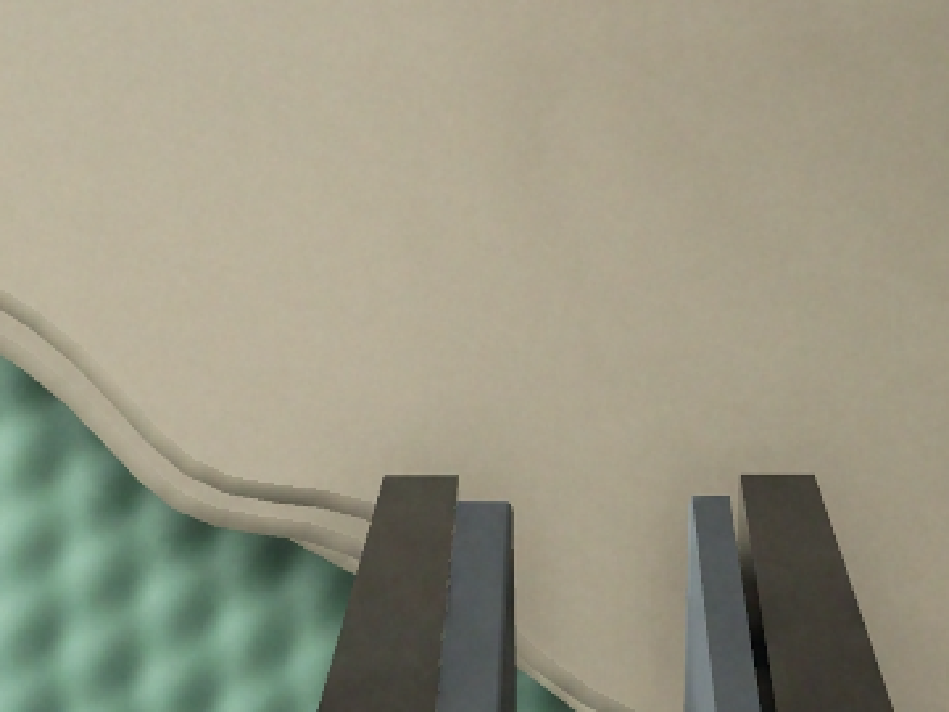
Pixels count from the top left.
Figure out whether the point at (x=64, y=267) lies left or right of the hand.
left

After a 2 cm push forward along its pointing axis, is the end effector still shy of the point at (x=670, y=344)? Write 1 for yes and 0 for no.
1

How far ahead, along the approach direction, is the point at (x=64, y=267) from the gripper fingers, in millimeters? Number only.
40

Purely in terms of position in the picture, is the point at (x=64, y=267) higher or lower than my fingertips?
higher

